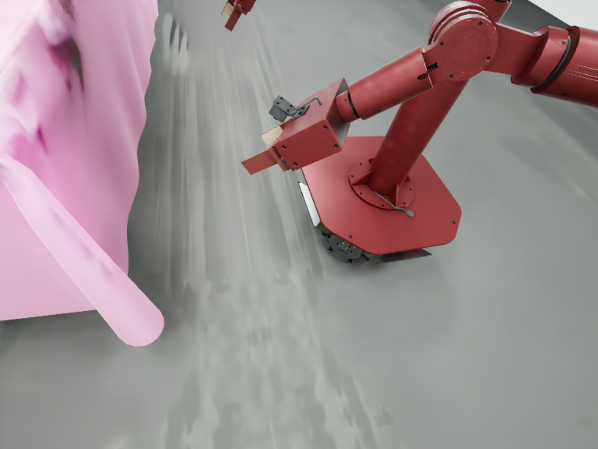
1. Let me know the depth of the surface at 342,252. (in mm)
1087mm
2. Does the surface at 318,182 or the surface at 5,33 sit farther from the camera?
the surface at 318,182
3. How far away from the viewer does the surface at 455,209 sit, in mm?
1098mm
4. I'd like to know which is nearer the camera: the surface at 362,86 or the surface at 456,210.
the surface at 362,86
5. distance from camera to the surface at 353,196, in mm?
1041mm
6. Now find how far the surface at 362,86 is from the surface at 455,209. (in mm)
918mm
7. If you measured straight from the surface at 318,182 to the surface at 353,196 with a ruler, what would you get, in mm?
134mm
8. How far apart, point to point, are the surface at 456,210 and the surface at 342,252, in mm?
454mm
